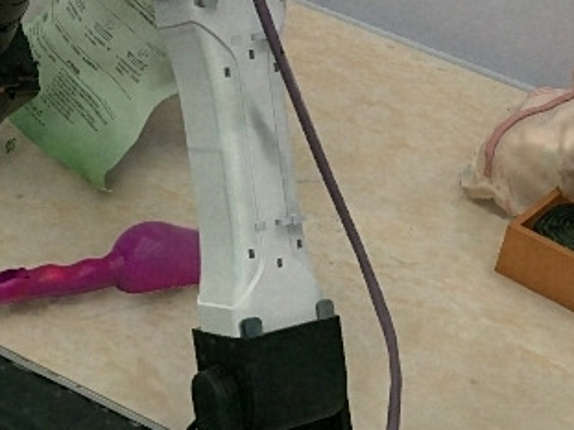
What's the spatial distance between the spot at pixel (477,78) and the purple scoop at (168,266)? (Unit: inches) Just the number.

22.1

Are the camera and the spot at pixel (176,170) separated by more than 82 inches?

No.

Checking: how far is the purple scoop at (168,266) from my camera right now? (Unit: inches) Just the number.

40.3

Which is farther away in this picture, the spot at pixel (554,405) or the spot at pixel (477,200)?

spot at pixel (477,200)

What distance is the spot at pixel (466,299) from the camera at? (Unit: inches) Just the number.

43.1

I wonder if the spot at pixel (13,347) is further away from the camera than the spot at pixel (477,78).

No.

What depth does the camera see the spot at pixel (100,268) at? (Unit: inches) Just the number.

40.0

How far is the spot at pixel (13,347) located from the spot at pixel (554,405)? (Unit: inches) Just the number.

16.0

